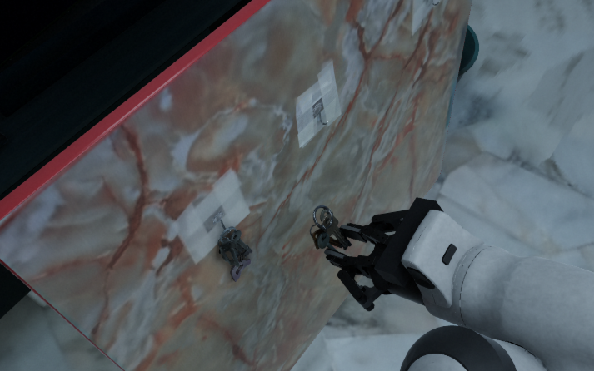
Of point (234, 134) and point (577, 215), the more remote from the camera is point (577, 215).
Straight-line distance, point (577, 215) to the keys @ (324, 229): 135cm.
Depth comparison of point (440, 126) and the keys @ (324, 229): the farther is point (440, 126).
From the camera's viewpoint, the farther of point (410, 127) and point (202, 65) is point (410, 127).
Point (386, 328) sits 152cm from the camera.
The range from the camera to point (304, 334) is 119cm.
